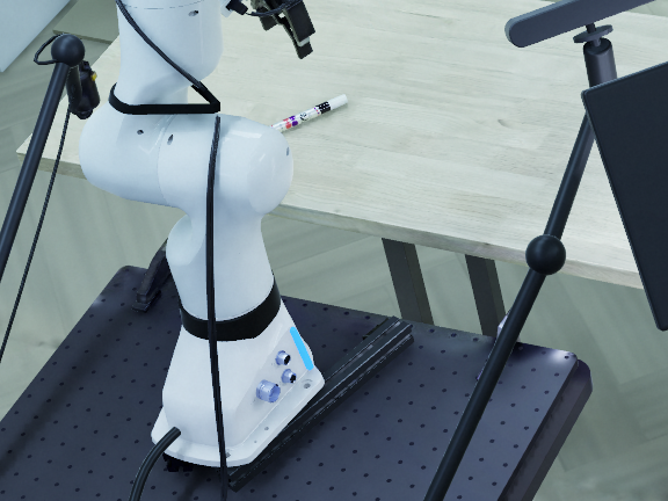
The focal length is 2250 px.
**Question:** How far does the surface at [161, 471] lie from the point of view of this shot?
**Answer:** 2.66 m

**Question:** Measure the surface at [175, 97] to the surface at [103, 143], straight line.
**Answer:** 0.09 m

**Question:** Give me the range from the camera to the surface at [598, 371].
**Answer:** 3.71 m

**Question:** Depth of the surface at [240, 91] from the viewer?
**Answer:** 3.33 m

**Question:** Find the depth of the surface at [175, 97].
**Answer:** 2.47 m

**Question:** what is distance of the surface at [284, 180] to the camera
**Answer:** 2.43 m

**Question:** Report the depth value at the surface at [435, 241].
**Answer:** 3.00 m

**Question:** what's the real distance the surface at [240, 91] to the surface at [435, 241]
**Answer:** 0.48 m

